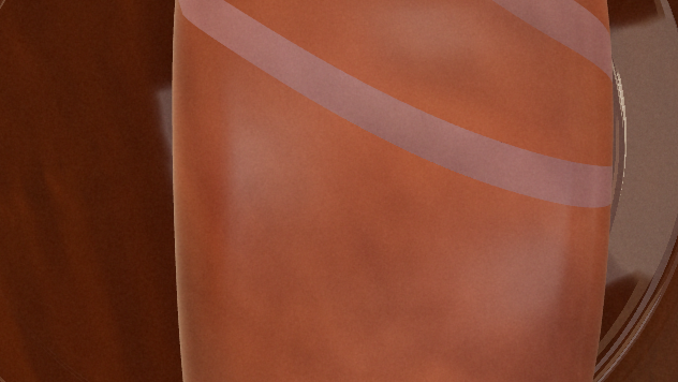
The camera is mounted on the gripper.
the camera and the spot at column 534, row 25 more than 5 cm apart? Yes
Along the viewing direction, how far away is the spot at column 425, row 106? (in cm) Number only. 7.6
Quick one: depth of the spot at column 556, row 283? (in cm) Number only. 8.0
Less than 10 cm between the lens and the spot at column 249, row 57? Yes
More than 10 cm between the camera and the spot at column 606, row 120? No
